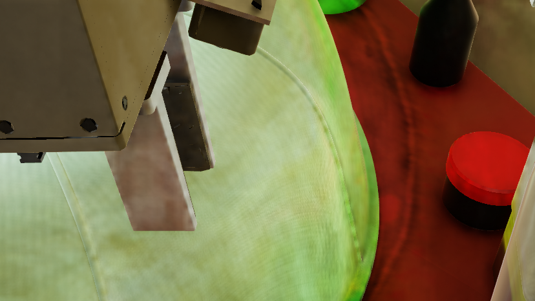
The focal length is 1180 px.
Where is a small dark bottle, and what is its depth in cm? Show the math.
Pixel: (446, 24)
Edges: (414, 35), (470, 47)
Size in pixels = √((470 − 414)² + (47 − 35)²) = 57 px
Actual size ≈ 3.9 cm
Distance from the camera = focal length × actual size / size in pixels = 1180 × 3.9 / 57 = 80.7 cm
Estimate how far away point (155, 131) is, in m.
0.415
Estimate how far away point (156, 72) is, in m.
0.391
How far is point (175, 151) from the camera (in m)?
0.427
